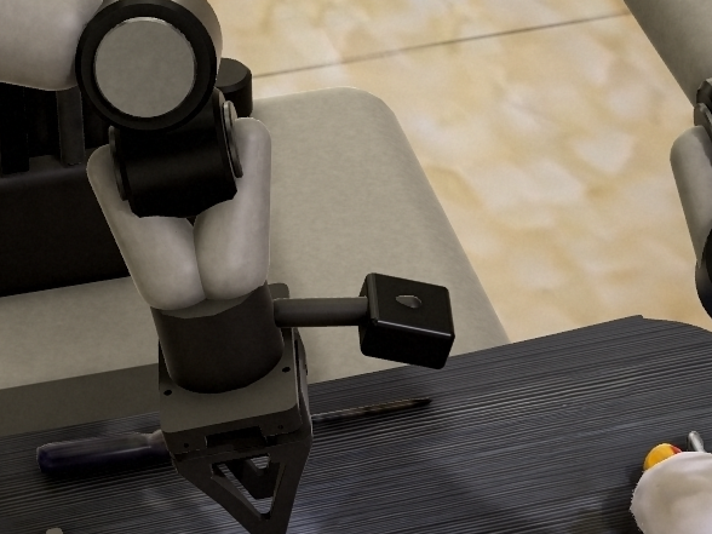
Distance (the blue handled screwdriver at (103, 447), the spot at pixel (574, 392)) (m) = 0.26
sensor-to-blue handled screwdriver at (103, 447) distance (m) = 1.83
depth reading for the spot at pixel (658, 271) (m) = 2.42
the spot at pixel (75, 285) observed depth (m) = 2.06
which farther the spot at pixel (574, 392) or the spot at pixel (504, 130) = spot at pixel (504, 130)
